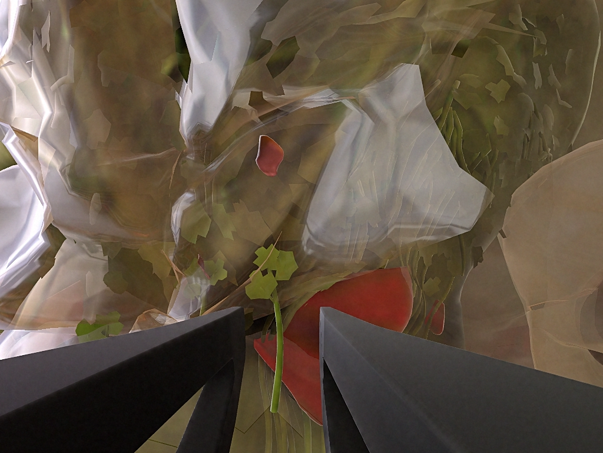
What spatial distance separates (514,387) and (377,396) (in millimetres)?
11

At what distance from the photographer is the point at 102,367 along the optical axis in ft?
0.101

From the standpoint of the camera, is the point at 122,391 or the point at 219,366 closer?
the point at 122,391

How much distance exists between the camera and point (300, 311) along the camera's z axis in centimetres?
12.2

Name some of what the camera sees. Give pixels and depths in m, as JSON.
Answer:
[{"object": "green long stem sprig", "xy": [278, 382], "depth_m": 0.106}]

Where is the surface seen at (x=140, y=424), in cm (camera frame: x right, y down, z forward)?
(-1.7, 2.1, 3.5)

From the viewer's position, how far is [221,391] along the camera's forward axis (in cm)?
7.2

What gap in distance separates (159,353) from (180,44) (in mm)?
118

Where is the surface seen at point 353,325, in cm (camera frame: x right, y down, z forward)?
(0.8, 1.6, 5.5)

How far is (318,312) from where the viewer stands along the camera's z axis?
123 millimetres

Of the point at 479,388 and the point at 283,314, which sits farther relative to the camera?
the point at 283,314

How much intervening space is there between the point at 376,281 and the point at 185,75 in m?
0.102

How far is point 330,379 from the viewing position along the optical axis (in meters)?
0.074

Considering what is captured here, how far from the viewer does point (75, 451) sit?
0.026m

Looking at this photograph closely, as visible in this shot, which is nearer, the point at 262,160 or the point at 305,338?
the point at 262,160

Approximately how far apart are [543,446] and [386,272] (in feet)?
0.391

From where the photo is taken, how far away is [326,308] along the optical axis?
0.263 feet

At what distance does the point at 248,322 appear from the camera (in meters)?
0.110
